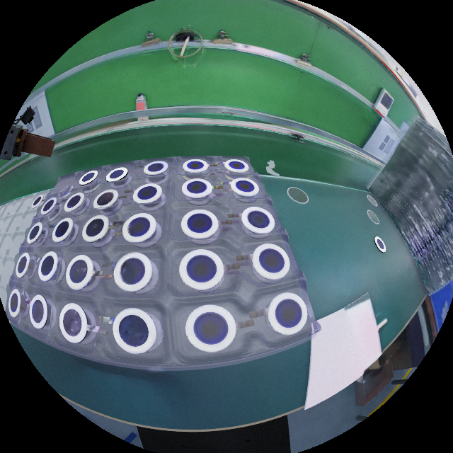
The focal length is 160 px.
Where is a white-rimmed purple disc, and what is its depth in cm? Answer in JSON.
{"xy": [199, 165], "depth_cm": 25.4}
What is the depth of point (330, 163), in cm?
45.1
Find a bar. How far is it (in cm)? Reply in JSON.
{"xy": [241, 47], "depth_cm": 27.2}
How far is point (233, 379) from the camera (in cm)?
11.0
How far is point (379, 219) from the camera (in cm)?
30.3
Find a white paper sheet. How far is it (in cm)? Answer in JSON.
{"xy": [344, 352], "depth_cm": 12.2}
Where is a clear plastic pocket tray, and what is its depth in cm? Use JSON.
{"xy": [168, 320], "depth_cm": 11.2}
